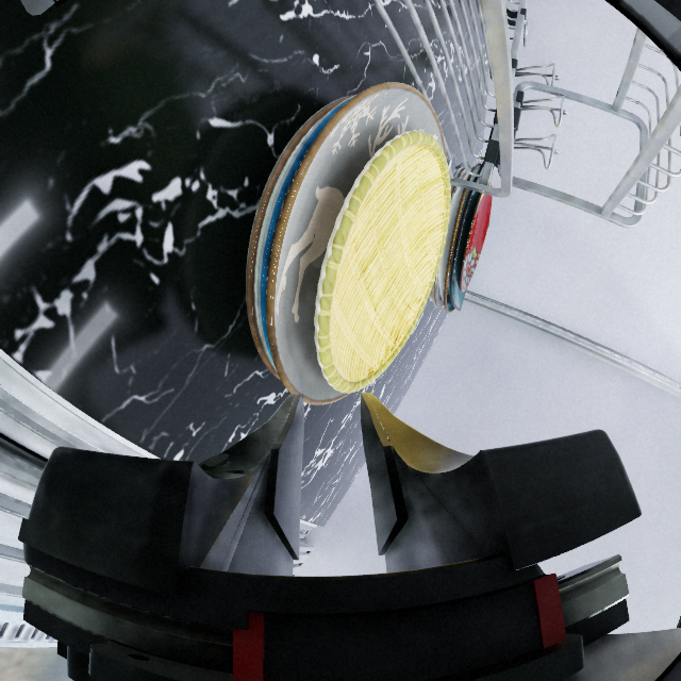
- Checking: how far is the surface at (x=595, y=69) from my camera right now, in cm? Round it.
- The surface at (x=595, y=69) has a depth from the camera of 30 cm.
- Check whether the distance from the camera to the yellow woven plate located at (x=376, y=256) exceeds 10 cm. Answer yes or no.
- yes
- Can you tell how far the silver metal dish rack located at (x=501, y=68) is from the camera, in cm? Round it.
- Along the camera's viewing axis, the silver metal dish rack located at (x=501, y=68) is 12 cm out.
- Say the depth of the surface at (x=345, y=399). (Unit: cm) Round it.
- Relative to the camera, the surface at (x=345, y=399) sits at a depth of 38 cm.
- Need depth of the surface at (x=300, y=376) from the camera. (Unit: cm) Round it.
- From the viewpoint of this photo, the surface at (x=300, y=376) is 19 cm away.
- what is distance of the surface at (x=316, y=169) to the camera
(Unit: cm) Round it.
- Relative to the camera, the surface at (x=316, y=169) sits at a depth of 13 cm.
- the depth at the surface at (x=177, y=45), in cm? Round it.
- The surface at (x=177, y=45) appears at a camera distance of 8 cm.
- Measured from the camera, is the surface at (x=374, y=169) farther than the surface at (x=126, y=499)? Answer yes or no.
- yes
